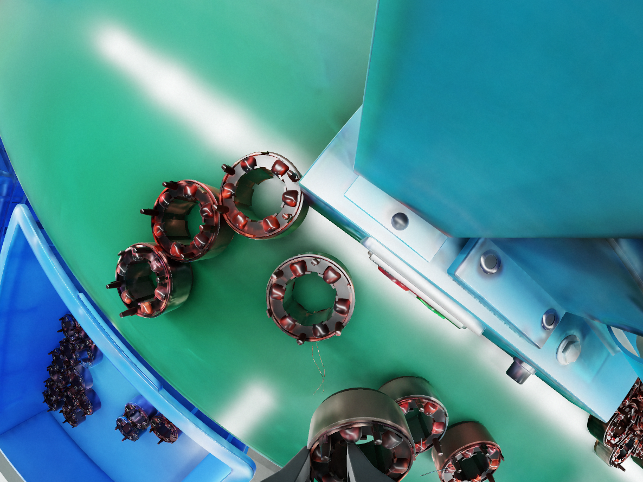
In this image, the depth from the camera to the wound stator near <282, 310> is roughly 6.3 in.
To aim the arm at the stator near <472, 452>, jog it 3.7 in right and 1.8 in down.
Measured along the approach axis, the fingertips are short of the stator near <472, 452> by 1.6 in.
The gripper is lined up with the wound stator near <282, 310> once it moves 1.0 in left and 2.3 in up.
